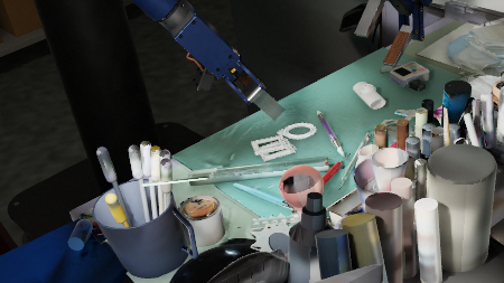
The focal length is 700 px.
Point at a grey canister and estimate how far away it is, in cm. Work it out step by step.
Pixel: (467, 203)
Edges: (462, 144), (462, 271)
Span in pixels = 271 - 144 = 127 px
True span ≈ 14.3 cm
Depth = focal length · true span / span in pixels = 700 · 14.3 / 127 = 78.8 cm
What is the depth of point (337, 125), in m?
1.05
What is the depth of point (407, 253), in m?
0.77
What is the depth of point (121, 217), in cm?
74.2
